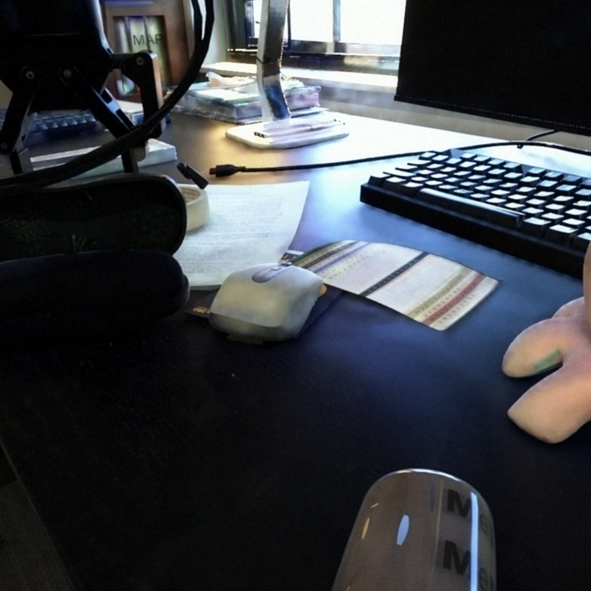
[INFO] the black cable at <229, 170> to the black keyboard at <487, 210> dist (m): 0.366
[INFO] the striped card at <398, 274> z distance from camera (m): 0.440
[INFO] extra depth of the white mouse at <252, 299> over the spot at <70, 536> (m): 0.123
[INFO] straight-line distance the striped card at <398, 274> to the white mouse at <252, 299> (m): 0.135
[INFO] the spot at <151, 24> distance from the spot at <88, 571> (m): 1.827
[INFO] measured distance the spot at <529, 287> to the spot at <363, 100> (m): 0.936
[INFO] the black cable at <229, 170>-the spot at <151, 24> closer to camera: black cable at <229, 170>
